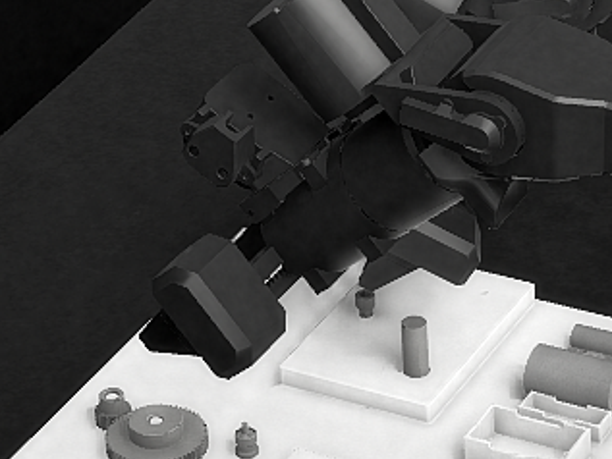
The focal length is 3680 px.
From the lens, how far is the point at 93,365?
2.342 metres

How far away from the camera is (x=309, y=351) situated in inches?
90.65

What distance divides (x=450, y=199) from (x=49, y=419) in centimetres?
59.6

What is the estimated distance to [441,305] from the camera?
233.9 centimetres

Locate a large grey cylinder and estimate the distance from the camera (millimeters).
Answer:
(605,378), 2231 millimeters

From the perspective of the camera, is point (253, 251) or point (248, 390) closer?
point (253, 251)

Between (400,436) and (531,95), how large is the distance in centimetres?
58.7

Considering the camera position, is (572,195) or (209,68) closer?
(572,195)

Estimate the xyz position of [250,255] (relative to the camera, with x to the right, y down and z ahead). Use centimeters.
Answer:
(-2.9, 1.4, 192.5)

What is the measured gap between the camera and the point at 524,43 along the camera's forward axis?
5.630 feet

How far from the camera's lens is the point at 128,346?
234.4 cm

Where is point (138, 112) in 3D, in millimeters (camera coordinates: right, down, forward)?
(-119, -83, 2614)

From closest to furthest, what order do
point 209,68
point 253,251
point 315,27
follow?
point 315,27 < point 253,251 < point 209,68

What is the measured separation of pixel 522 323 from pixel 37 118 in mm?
449

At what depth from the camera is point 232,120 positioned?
1799 mm

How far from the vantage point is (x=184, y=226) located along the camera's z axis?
2479mm

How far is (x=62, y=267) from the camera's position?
2.444 meters

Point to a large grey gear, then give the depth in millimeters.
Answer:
(155, 448), 2228 millimeters

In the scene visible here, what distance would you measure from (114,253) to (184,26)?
31.5cm
